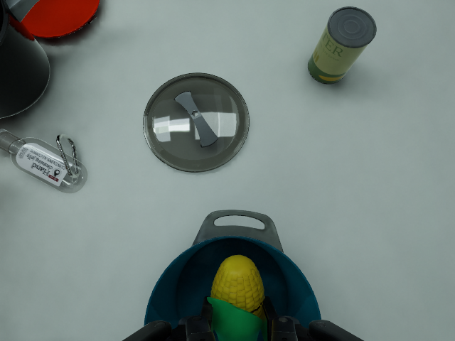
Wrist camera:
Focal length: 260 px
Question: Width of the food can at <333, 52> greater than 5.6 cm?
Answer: No.

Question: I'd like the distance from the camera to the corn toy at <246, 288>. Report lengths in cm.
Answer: 16.2 cm.

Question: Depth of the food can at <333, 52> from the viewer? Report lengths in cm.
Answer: 24.5 cm.

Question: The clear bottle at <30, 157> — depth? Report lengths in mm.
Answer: 252 mm.

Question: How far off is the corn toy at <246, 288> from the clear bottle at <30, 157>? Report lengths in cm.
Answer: 23.7 cm.

